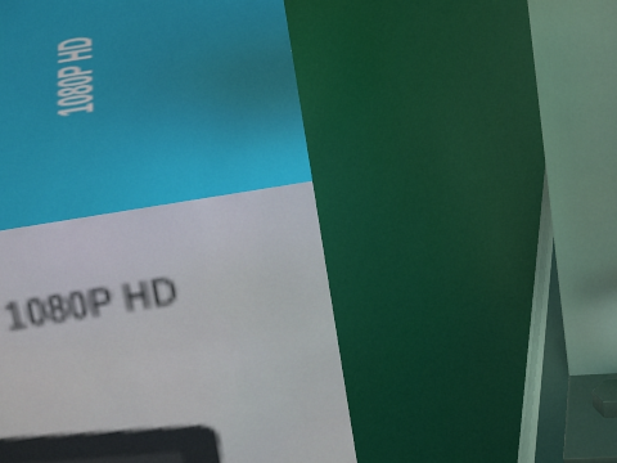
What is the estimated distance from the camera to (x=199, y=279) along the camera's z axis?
2.154 feet

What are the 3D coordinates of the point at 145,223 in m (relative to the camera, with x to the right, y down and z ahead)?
(-0.037, -0.002, 0.648)

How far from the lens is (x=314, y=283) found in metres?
0.66

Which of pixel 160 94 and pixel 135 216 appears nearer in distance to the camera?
pixel 135 216

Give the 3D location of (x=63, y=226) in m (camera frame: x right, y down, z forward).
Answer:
(-0.056, -0.001, 0.647)

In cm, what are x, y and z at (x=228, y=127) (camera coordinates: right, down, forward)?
(-1.9, -2.4, 67.4)

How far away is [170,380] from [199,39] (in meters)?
0.10

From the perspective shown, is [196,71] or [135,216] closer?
[135,216]

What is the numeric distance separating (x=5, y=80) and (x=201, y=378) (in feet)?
0.32

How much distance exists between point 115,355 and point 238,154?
55 millimetres

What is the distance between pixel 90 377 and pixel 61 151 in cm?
5.4

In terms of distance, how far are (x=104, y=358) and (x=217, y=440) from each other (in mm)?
36

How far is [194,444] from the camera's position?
0.68m

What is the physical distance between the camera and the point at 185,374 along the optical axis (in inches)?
26.34

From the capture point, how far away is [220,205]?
647 millimetres

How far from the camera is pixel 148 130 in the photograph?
0.68 metres

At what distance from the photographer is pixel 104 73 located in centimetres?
70.8

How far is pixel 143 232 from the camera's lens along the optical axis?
649 mm

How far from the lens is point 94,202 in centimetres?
65.1
